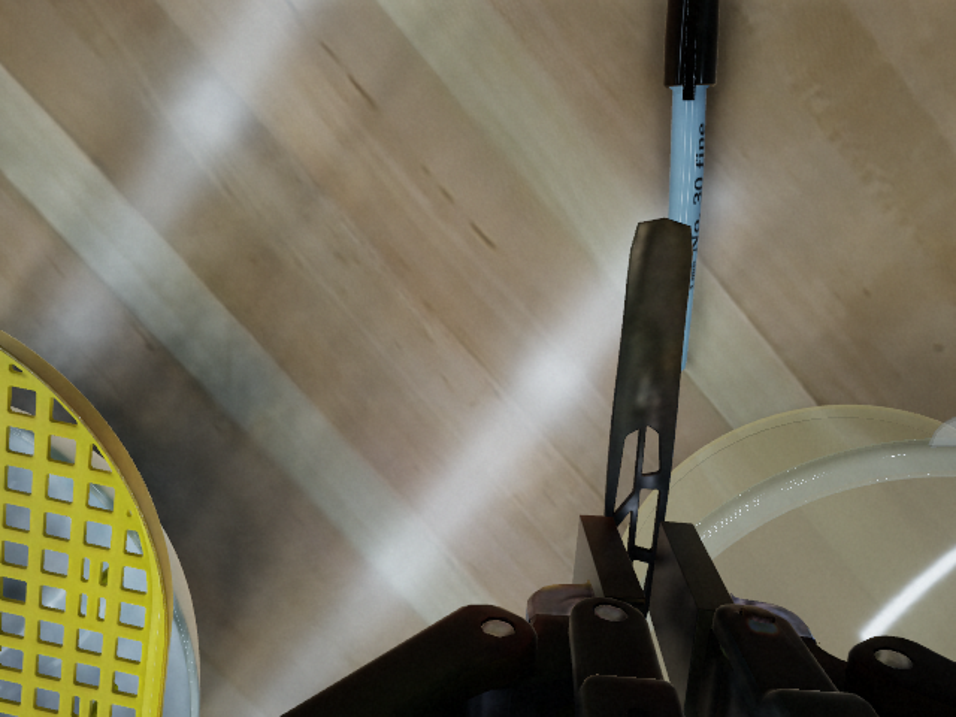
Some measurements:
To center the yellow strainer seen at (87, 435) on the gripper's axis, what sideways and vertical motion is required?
5.2 inches to the left and 0.7 inches up

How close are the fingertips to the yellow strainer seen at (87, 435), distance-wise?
around 5.3 inches

